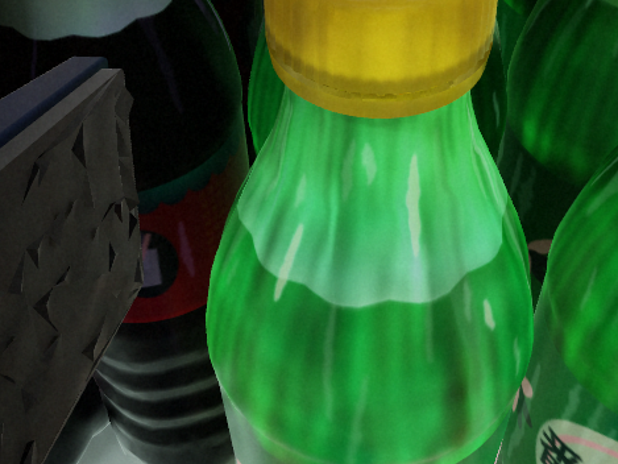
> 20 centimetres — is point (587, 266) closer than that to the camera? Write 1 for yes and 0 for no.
1
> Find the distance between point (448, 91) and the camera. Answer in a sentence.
It's about 10.1 centimetres away.
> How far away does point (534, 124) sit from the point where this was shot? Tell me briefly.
Somewhere near 18.9 centimetres.
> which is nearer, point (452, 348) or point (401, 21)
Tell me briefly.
Closer: point (401, 21)
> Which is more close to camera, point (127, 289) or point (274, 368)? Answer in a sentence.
Point (127, 289) is closer to the camera.
